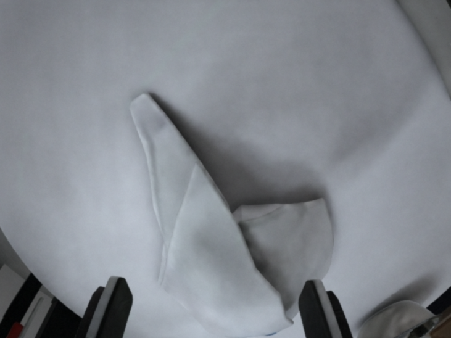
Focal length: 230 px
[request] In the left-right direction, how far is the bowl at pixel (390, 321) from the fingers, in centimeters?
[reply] right: 27.7
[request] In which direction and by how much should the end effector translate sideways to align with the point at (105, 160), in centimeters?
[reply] left: 8.3
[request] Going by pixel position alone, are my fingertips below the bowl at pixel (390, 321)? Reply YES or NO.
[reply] NO.
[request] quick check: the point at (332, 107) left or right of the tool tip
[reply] right
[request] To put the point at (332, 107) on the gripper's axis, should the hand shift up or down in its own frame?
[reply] up
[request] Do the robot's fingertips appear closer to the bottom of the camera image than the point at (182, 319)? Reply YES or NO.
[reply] NO.
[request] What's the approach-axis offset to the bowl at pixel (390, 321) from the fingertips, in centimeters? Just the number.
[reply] 2.4
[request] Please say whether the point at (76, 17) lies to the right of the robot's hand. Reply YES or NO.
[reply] NO.
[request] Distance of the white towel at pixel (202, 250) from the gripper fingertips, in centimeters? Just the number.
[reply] 3.0
